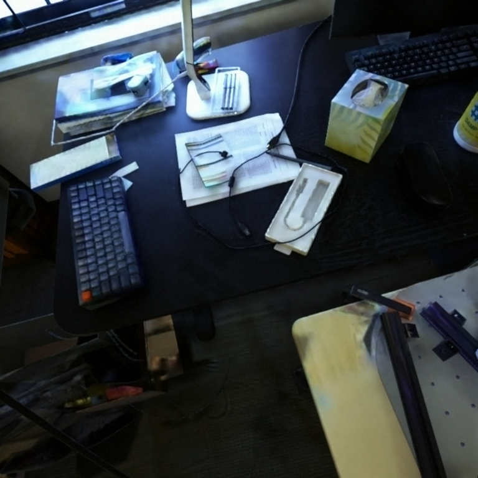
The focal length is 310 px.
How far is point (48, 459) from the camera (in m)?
1.049
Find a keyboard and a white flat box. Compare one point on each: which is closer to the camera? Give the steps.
Keyboard: at (105, 232), depth ≈ 69.0 cm
White flat box: at (83, 164), depth ≈ 82.5 cm
Depths: 69.0 < 82.5
Answer: keyboard
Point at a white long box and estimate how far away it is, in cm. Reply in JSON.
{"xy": [301, 215], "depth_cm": 68.1}
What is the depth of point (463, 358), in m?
0.492
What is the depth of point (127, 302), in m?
0.654
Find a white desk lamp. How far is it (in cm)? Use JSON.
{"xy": [198, 110], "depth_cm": 86.5}
